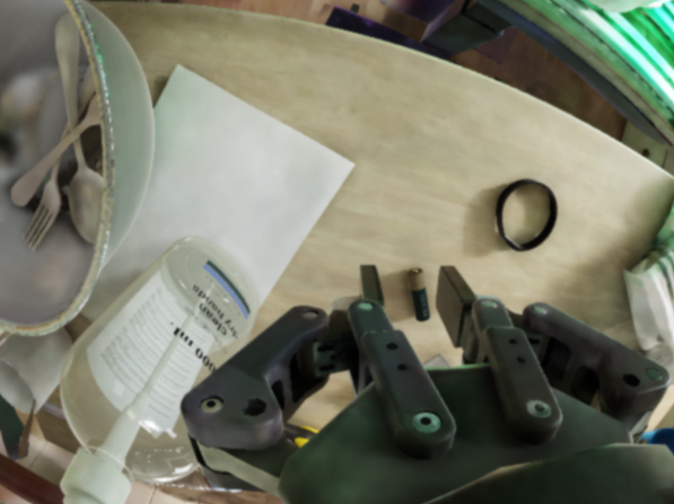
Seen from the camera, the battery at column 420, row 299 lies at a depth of thirty-two centimetres.
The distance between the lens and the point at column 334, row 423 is eight centimetres.
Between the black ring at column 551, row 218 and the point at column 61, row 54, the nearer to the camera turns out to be the point at column 61, row 54.
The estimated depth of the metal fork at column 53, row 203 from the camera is twenty-six centimetres.
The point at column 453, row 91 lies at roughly twenty-six centimetres from the camera.
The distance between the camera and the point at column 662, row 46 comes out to twenty-eight centimetres.
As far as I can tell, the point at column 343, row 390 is thirty-seven centimetres from the camera.
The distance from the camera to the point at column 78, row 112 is twenty-three centimetres.
